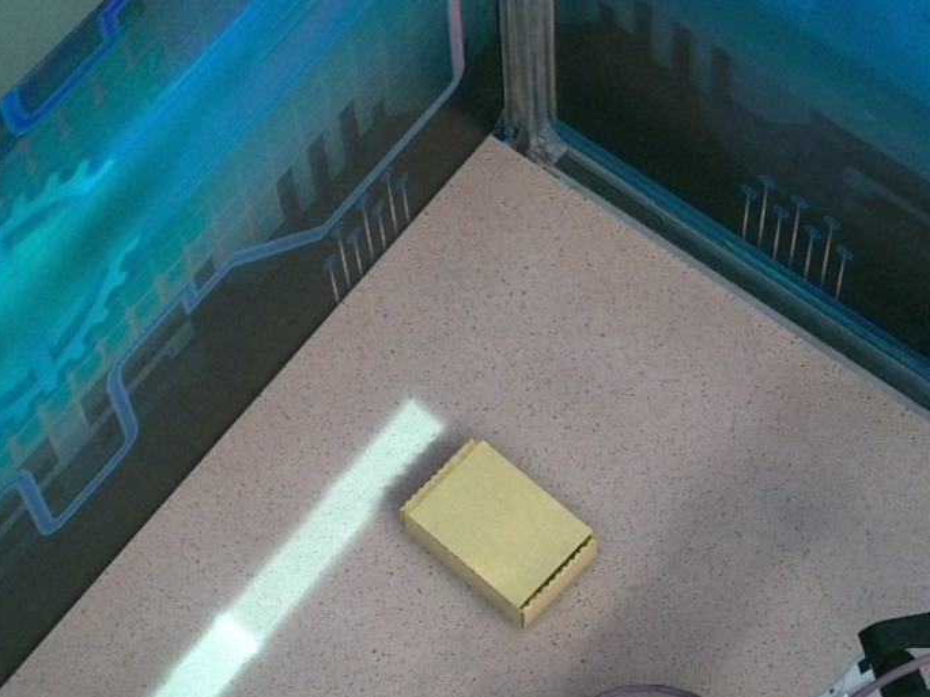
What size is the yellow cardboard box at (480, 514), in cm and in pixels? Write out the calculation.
Actual size ≈ 16.0 cm
Endpoints: (433, 475), (565, 586)
Apparent size = √((565 − 433)² + (586 − 475)²) = 172 px
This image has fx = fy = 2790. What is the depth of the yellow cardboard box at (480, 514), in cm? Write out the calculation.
Distance from the camera = focal length × actual size / apparent size = 2790 × 16.0 / 172 = 259.5 cm
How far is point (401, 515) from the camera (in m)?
2.593
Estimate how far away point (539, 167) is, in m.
2.773
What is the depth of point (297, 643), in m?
2.575
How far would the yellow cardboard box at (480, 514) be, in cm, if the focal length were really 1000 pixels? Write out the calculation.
Distance from the camera = focal length × actual size / apparent size = 1000 × 16.0 / 172 = 93.0 cm
